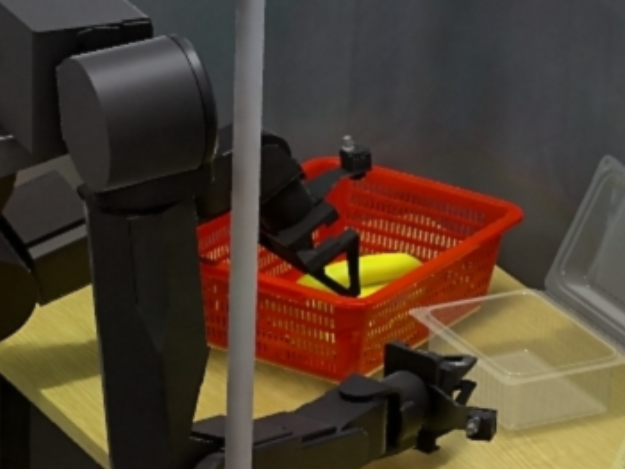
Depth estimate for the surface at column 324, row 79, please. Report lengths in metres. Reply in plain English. Roughly 4.74 m from the viewpoint.
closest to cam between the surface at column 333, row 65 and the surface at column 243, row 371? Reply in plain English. Going with the surface at column 243, row 371.
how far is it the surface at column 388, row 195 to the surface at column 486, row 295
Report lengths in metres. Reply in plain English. It comes to 0.16 m.
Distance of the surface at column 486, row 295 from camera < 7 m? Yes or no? yes
